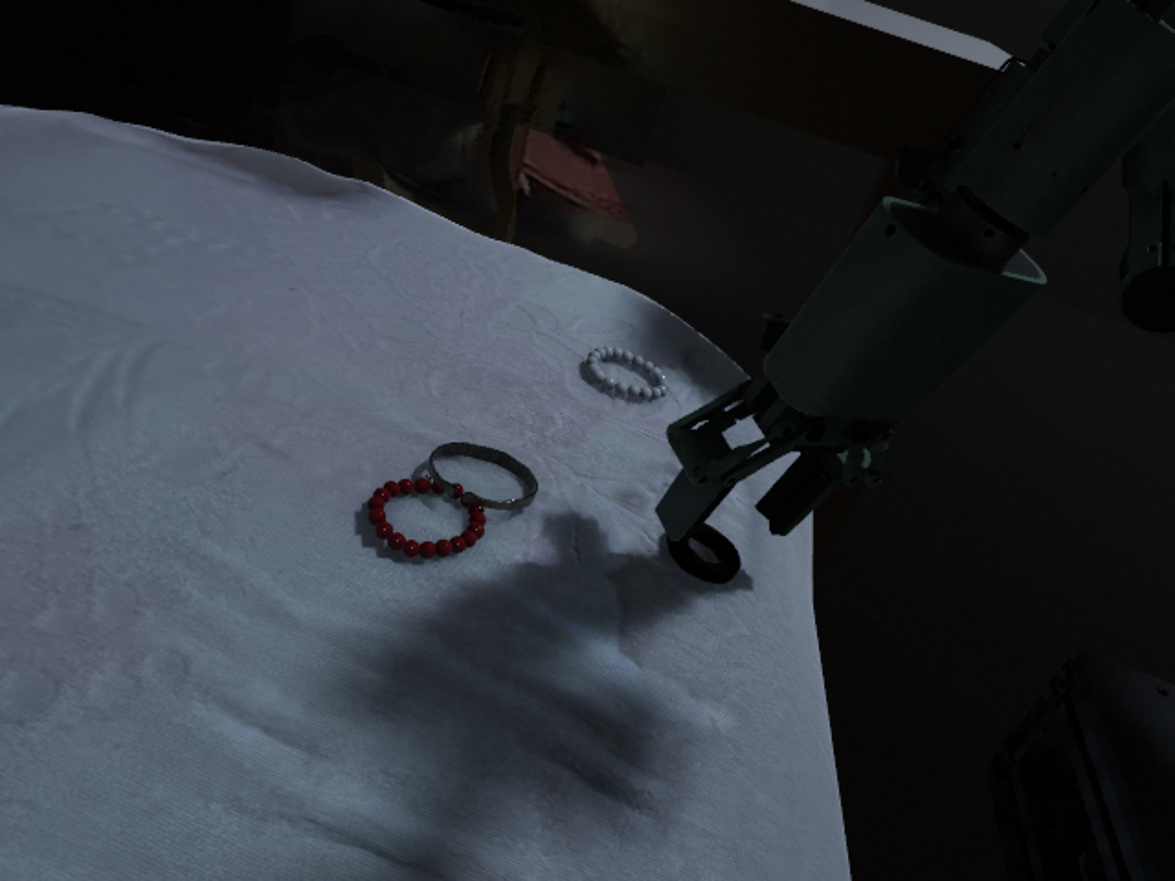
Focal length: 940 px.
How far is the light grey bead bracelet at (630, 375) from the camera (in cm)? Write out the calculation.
Physical size ~ 6.4 cm
Endpoints: (587, 358), (668, 390)
Apparent size = sqrt((668 - 587)**2 + (390 - 358)**2) = 87 px
Depth = focal length * physical size / apparent size = 940 * 6.4 / 87 = 69.1 cm
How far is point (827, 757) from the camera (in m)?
0.487
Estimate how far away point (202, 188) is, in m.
0.784
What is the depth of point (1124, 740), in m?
0.613
